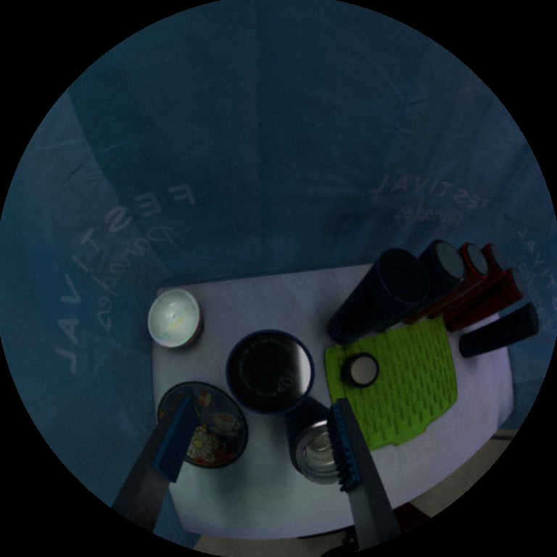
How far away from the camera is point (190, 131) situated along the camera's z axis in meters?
0.146

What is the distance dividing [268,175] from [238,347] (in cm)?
19.6

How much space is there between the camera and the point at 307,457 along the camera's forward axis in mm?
118

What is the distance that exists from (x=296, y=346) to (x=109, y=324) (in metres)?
0.272

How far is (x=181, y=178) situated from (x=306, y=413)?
294 mm

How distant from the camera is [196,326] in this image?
29.9 centimetres

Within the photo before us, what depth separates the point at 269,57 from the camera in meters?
0.093

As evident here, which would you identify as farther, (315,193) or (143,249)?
(143,249)

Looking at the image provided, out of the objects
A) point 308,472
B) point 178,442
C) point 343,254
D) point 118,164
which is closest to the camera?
point 178,442

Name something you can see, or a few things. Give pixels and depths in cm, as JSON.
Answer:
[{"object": "dark blue thermos", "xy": [484, 340], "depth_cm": 23.7}, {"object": "dark blue cylinder", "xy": [270, 381], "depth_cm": 12.1}]

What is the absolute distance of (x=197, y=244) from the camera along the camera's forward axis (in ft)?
0.987

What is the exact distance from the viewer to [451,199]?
26.6 cm

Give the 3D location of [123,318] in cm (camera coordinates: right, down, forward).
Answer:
(-25.6, 6.5, 24.9)

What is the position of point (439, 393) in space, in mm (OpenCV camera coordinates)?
(350, 249, 269)

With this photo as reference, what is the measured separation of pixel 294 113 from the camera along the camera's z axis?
0.491 feet

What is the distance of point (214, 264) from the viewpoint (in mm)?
364

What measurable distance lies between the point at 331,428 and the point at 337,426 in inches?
0.40

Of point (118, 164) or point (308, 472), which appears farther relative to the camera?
point (118, 164)
